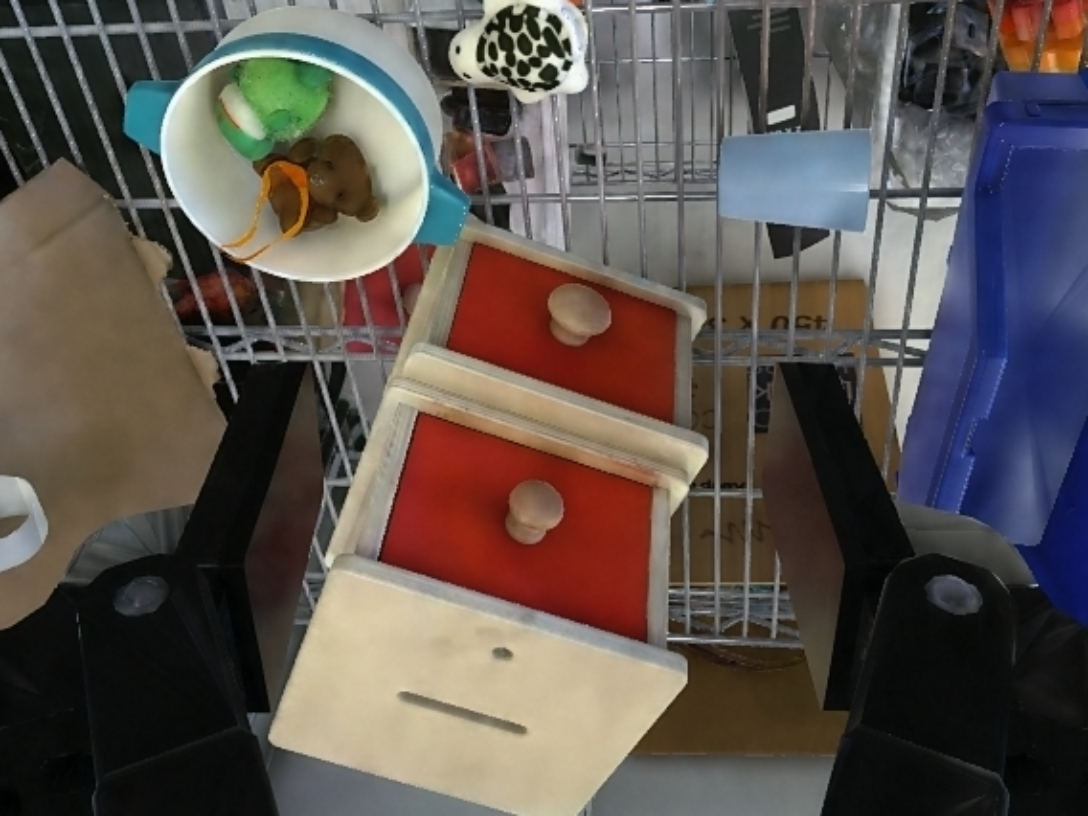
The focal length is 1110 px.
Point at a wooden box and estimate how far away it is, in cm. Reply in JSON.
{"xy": [592, 322], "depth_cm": 53.6}
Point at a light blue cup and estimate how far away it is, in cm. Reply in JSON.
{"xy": [805, 190], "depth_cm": 50.4}
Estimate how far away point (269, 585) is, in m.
0.118
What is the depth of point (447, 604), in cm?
43.1
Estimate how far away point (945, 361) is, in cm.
53.5
